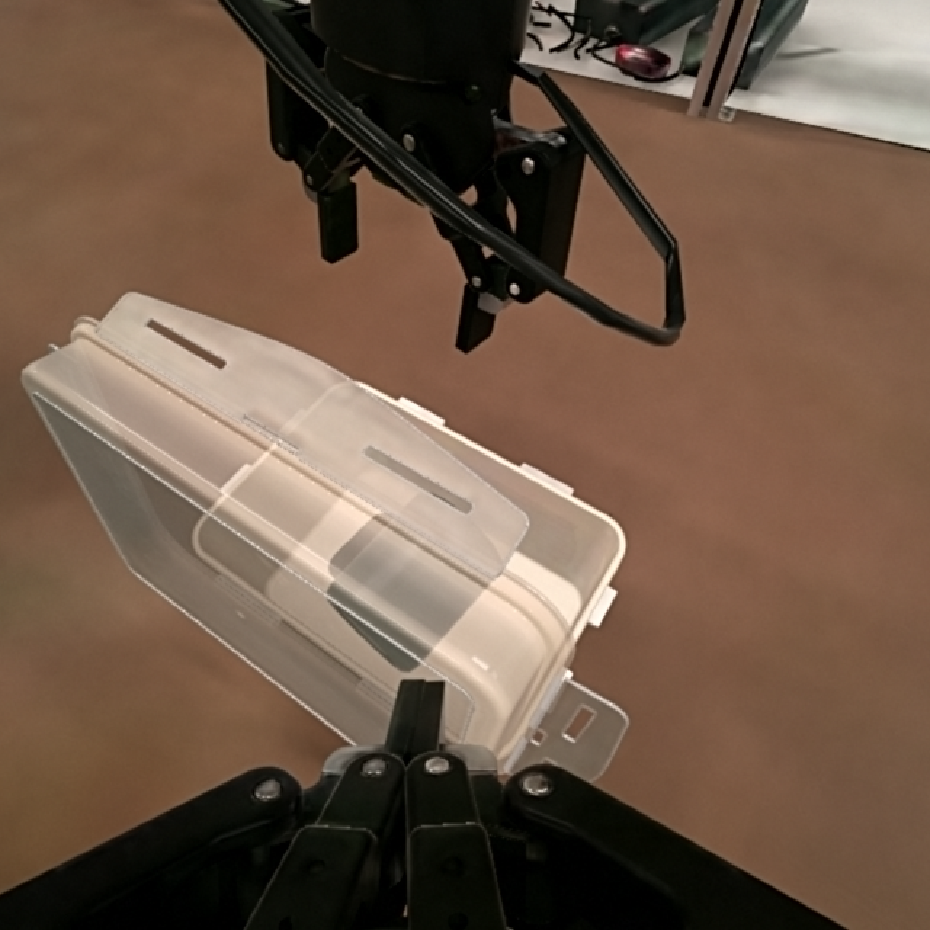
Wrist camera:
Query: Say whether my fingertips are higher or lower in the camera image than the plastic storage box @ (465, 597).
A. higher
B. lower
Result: B
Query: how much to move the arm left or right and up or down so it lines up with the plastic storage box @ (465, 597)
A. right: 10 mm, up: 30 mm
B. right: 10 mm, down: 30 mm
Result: A
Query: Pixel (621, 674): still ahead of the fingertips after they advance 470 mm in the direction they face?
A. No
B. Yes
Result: A
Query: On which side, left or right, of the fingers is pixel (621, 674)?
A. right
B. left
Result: A
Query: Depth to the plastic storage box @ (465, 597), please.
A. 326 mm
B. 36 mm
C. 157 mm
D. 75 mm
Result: C
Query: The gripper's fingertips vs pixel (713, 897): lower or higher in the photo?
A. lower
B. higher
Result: B
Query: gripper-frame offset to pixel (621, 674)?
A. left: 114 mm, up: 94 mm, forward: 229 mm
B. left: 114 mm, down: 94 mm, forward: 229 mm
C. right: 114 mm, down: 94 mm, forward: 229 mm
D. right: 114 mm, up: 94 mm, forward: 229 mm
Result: C
